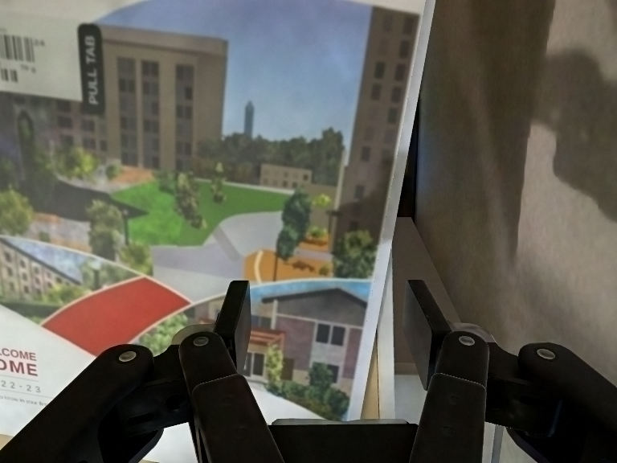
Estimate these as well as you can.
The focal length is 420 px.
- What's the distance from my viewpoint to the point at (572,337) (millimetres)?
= 221
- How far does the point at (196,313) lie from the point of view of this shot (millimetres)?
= 211
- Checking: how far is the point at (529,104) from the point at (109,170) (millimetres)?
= 256
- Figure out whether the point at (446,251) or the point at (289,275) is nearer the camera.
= point at (289,275)
